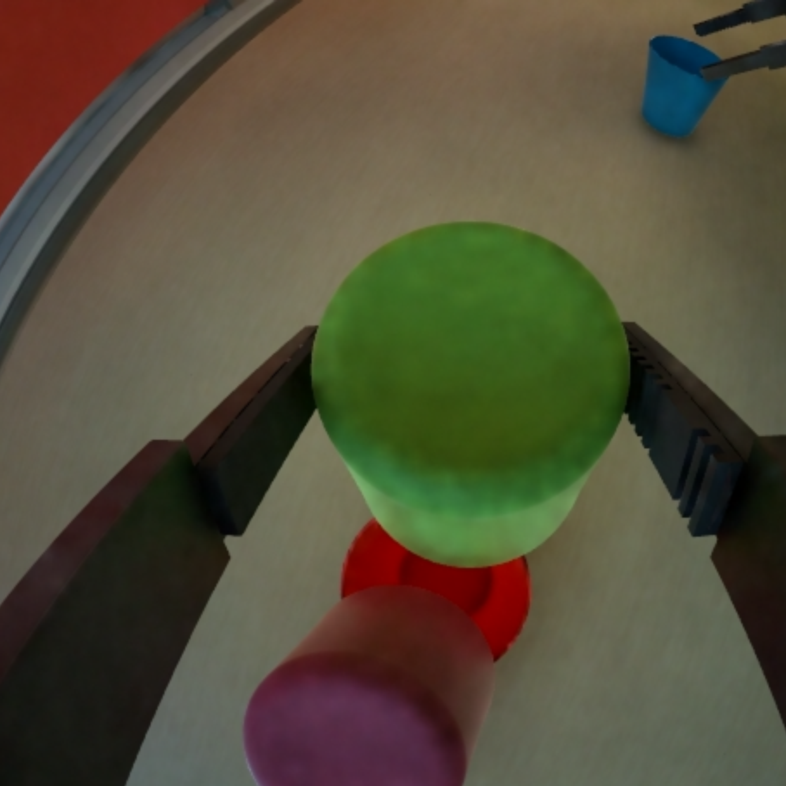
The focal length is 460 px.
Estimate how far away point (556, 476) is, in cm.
6.7
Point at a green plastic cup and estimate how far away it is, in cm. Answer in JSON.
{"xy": [459, 412], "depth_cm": 6.9}
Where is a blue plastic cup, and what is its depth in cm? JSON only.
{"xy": [674, 85], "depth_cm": 28.1}
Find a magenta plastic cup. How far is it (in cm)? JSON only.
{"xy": [397, 686], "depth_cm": 8.8}
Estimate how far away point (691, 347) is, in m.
0.281
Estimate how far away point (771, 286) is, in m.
0.292
